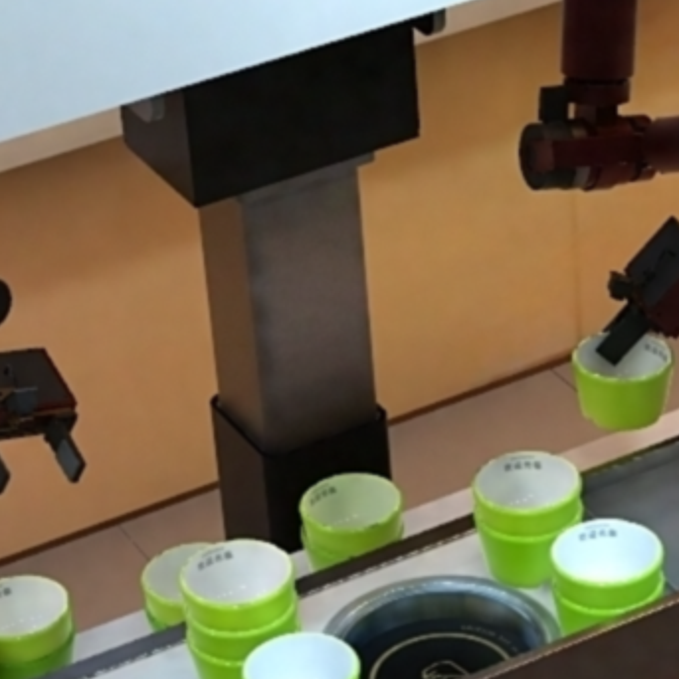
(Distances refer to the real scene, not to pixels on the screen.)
What's the straight distance from pixel (497,97) over to pixel (208,608)? 6.8ft
What's the straight distance from pixel (291,272) over to pixel (626,258)? 5.7ft
What's the straight distance from pixel (187,404) over to pixel (240,634)? 6.3ft
